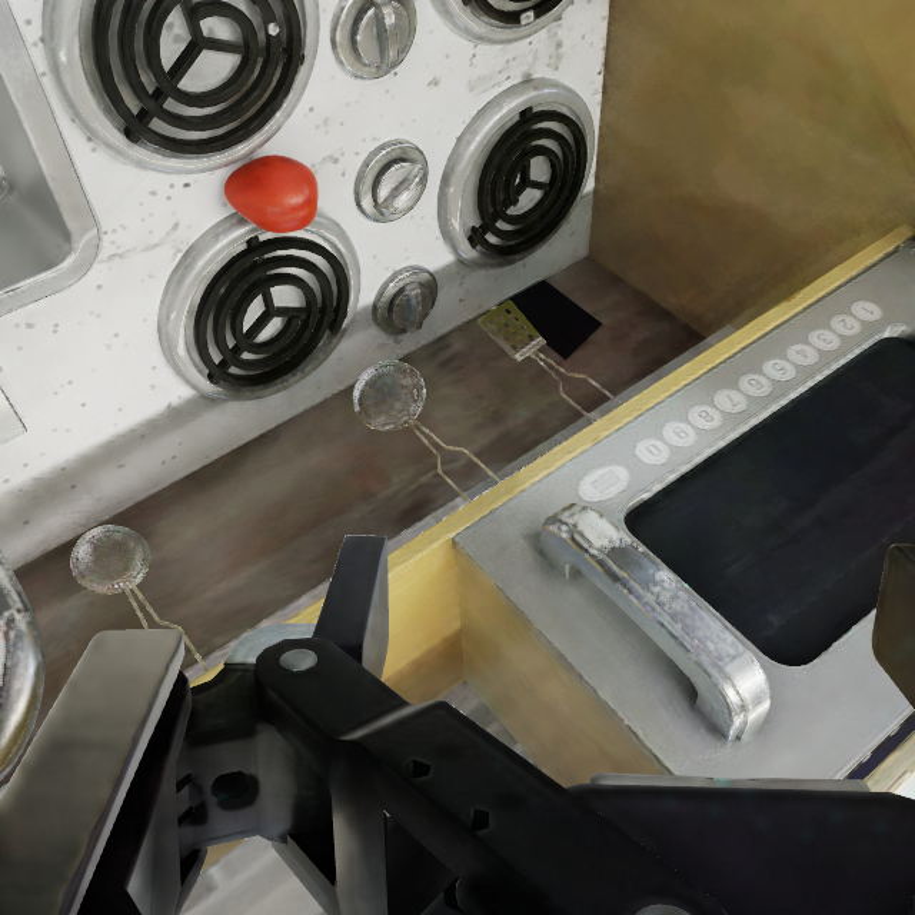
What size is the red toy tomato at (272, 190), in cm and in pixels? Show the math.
True size: about 4.5 cm
Edges: (245, 163), (308, 225)
Size in pixels = sqrt((308 - 245)^2 + (225 - 163)^2) = 88 px
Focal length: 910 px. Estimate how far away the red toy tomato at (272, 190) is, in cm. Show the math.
Depth = focal length * true size / size in pixels = 910 * 4.5 / 88 = 46.5 cm
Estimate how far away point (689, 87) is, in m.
0.570
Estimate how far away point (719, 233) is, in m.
0.612
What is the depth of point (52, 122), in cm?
41.9
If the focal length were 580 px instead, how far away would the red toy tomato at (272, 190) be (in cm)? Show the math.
Depth = focal length * true size / size in pixels = 580 * 4.5 / 88 = 29.7 cm
